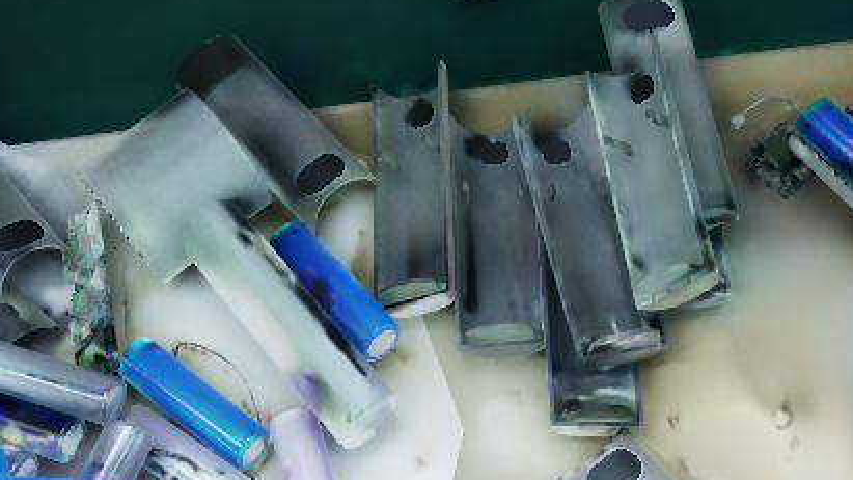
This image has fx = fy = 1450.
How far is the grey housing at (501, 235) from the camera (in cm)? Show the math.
True size: about 3.2 cm
Opposite edges: (452, 237), (537, 234)
Size in the image = sqrt((537 - 452)^2 + (237 - 234)^2) = 85 px
Distance from the camera = focal length * true size / size in the image = 1450 * 3.2 / 85 = 54.6 cm
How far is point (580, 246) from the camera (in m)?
0.536
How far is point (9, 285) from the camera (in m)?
0.569
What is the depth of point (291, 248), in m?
0.551
